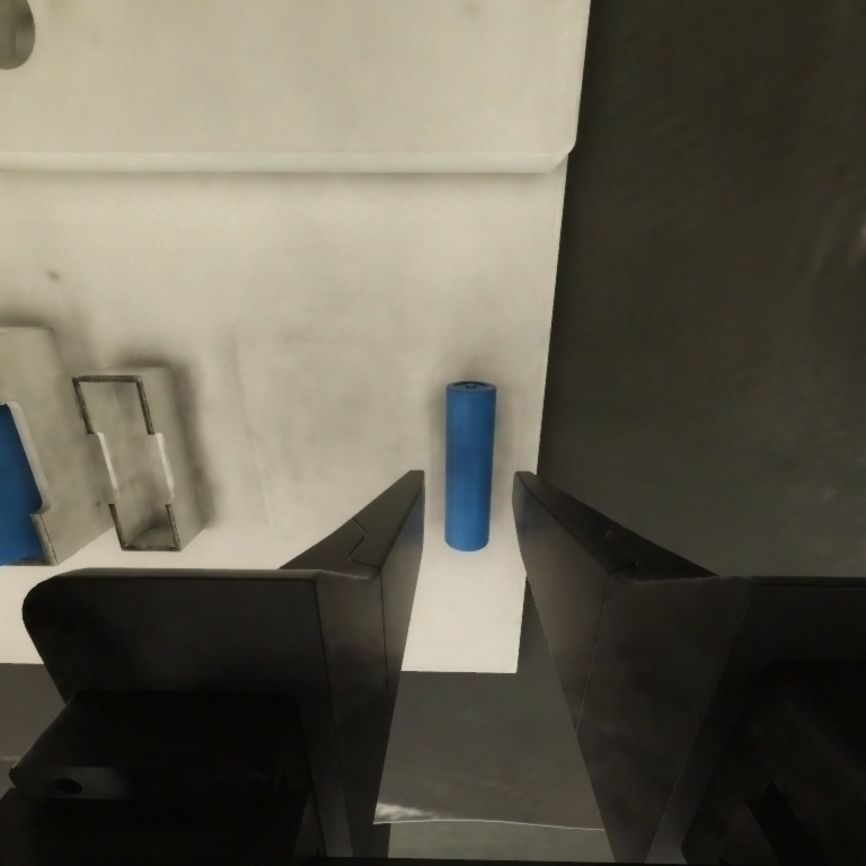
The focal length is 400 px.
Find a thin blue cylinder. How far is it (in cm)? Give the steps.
Pixel: (474, 485)
Endpoints: (468, 551), (471, 381)
Apparent size = sqrt((471 - 468)^2 + (551 - 381)^2) = 170 px
Physical size: about 5.0 cm
Depth = focal length * physical size / apparent size = 400 * 5.0 / 170 = 11.8 cm
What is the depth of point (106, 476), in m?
0.13
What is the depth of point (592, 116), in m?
0.10
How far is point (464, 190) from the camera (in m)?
0.10
